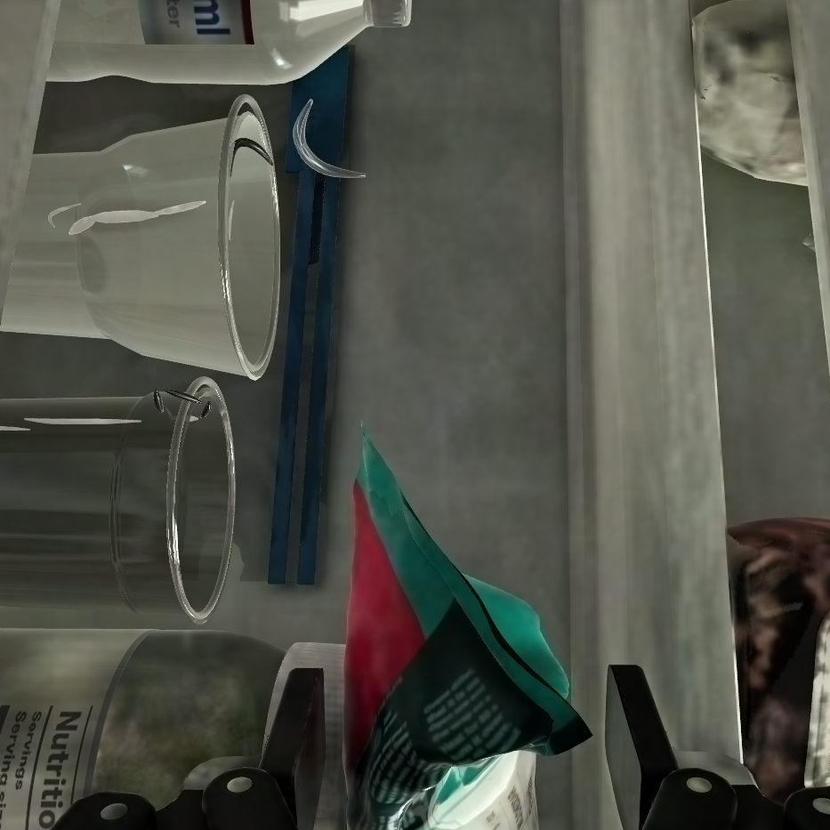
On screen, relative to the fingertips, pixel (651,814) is lower.
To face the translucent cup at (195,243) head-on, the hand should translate 7.2 cm to the left and 8.6 cm up.
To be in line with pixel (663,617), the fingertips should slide 4.8 cm to the right.
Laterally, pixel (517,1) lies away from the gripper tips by 2.4 cm to the right.
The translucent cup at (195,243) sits 26.3 cm from the camera.
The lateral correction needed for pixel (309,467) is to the left.
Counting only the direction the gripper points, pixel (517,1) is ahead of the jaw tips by 27.8 cm.
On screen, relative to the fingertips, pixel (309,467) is higher.
